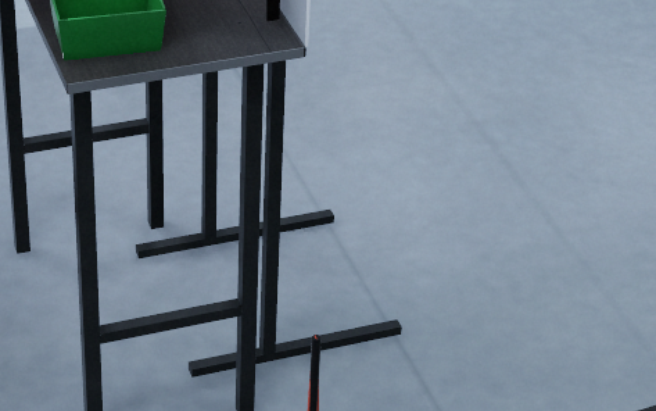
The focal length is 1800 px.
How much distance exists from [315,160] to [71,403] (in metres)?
0.98

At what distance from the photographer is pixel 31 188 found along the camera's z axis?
160.60 inches

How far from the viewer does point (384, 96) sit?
4454 millimetres

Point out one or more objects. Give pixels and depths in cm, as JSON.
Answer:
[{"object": "bin", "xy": [97, 15], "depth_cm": 288.0}]

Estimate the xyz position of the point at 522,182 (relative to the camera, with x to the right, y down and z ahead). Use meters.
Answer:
(0.450, -0.053, 4.183)

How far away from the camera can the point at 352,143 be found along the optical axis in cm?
428.1

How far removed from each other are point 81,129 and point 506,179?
1.46m

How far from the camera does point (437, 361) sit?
366.3 cm

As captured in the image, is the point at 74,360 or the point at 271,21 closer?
the point at 271,21

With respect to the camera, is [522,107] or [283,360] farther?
[522,107]

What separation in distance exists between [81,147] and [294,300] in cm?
91.5

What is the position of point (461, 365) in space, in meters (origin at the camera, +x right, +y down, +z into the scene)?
(0.269, 0.324, 3.656)

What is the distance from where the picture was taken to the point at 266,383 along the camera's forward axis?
3585mm

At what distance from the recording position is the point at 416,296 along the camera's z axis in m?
3.83

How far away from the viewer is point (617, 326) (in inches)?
148.73

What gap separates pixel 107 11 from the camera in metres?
3.01

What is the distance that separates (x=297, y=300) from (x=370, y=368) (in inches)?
10.09

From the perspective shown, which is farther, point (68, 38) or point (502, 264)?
point (502, 264)
